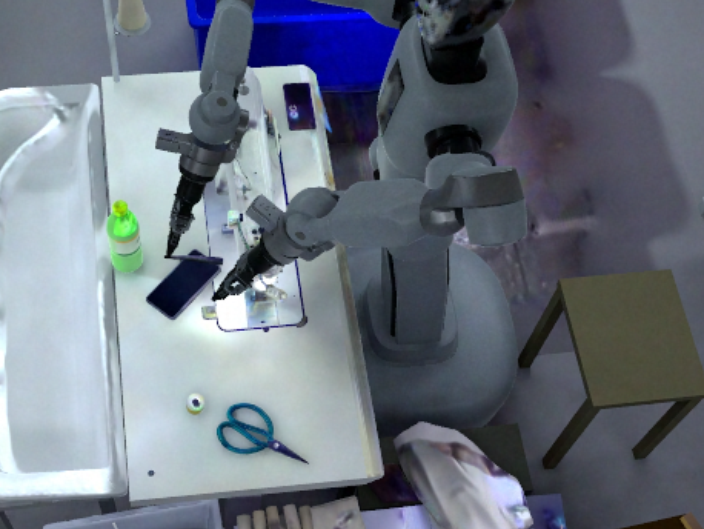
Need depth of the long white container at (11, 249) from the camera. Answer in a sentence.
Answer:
Along the camera's viewing axis, the long white container at (11, 249) is 2.71 metres out.
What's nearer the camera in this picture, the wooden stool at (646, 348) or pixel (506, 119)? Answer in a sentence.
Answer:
Measured from the camera, the closer of the wooden stool at (646, 348) and pixel (506, 119) is pixel (506, 119).
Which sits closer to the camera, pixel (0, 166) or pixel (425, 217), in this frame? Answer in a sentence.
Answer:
Between pixel (0, 166) and pixel (425, 217), the lens is nearest to pixel (425, 217).
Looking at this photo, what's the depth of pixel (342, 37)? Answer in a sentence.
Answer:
The z-distance from the camera to pixel (342, 37) is 3.49 metres.
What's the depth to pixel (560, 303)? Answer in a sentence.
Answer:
The camera is separated from pixel (560, 303) by 2.94 metres.
